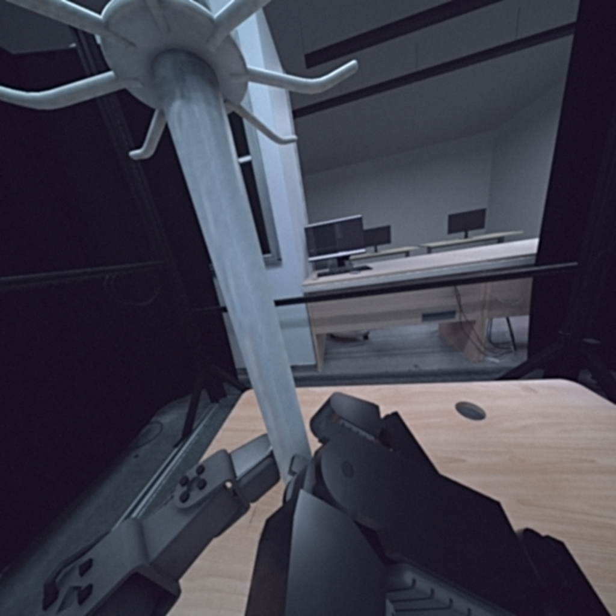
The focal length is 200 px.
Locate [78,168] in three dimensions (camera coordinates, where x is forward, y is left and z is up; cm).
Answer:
(104.1, 121.9, 73.9)

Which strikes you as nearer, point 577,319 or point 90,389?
point 577,319

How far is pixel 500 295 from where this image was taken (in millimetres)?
1256

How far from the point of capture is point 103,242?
114.9 cm

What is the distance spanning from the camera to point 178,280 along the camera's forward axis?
3.824 feet

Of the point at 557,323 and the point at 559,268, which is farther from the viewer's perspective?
the point at 557,323

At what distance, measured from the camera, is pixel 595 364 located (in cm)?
86.5

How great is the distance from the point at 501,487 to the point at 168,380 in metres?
1.76

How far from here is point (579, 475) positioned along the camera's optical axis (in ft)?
0.92

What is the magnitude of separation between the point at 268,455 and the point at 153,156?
1.54m

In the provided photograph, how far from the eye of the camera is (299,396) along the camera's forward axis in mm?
526

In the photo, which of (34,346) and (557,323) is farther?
(557,323)

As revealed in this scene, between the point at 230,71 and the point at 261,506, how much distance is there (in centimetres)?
45.8

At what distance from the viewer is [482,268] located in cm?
120.5

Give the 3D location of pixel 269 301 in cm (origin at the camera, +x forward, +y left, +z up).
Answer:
(7.9, 1.5, 0.3)

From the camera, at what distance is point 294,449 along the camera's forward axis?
93 millimetres

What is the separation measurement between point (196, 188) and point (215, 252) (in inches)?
0.79

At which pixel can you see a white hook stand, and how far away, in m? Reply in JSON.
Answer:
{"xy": [160, 38], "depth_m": 0.051}
